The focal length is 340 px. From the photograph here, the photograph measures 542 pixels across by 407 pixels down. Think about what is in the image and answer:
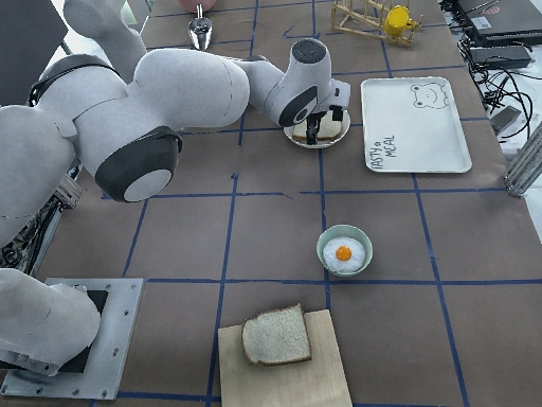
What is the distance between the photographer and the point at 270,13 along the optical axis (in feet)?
4.664

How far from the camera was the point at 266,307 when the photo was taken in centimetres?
75.7

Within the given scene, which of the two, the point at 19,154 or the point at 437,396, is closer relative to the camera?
the point at 19,154

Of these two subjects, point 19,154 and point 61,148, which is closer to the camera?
point 19,154

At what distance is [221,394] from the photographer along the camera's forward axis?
0.658 m

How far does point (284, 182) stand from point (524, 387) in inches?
25.87

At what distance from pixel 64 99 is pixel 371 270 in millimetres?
660

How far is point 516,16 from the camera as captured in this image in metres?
1.275

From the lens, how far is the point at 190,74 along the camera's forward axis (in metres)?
0.444

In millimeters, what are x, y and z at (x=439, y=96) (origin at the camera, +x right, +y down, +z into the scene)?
(514, -324, 1047)

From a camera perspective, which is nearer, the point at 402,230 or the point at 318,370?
the point at 318,370

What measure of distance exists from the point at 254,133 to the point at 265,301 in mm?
523

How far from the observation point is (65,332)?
0.672 metres

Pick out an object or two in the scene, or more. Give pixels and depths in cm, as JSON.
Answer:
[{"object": "metal scoop", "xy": [202, 38], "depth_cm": 136.9}, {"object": "light green bowl", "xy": [320, 247], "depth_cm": 78.2}, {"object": "yellow cup", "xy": [401, 16], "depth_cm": 112.2}, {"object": "white rectangular tray", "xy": [410, 143], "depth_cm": 96.0}, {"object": "wooden dish rack", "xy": [400, 40], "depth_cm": 120.5}, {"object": "bread slice", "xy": [272, 334], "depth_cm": 69.7}]

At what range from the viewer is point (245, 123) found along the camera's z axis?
108.2cm

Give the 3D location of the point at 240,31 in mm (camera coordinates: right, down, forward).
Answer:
(-120, -687, 1372)

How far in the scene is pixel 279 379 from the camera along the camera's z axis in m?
0.662

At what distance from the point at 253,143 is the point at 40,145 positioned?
693 millimetres
